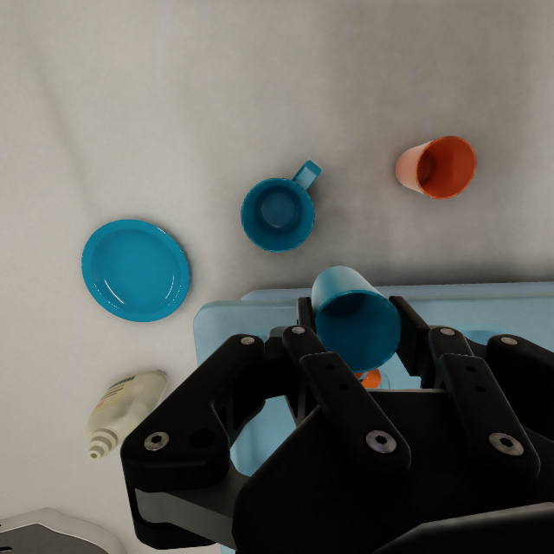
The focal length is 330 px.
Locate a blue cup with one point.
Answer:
(289, 223)

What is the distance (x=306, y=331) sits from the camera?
0.12m

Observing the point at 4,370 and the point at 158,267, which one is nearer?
the point at 158,267

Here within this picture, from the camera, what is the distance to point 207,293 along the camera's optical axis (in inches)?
12.53

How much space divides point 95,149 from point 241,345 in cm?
25.2

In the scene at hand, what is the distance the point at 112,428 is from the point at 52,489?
220 mm

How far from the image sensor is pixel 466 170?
0.771 ft

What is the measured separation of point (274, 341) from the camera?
12.7 centimetres

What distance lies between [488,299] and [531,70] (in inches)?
7.28

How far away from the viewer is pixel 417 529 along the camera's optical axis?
0.129 ft

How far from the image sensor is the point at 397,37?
251 millimetres

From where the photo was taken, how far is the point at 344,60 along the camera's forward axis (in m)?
0.26

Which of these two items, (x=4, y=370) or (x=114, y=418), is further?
(x=4, y=370)

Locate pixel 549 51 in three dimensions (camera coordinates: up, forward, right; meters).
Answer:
(0.171, 0.253, 0.206)

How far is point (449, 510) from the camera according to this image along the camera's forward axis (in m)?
0.06

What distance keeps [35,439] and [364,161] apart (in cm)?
45.6

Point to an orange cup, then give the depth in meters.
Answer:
(450, 159), 0.251 meters

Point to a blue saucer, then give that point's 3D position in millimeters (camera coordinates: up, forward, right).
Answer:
[131, 277], at (0, 309, -135)

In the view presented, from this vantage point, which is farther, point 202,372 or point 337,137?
point 337,137

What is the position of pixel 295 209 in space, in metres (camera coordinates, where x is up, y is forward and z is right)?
(0.059, 0.288, 0.016)

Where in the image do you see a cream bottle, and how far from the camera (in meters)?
(123, 413), 0.291 meters
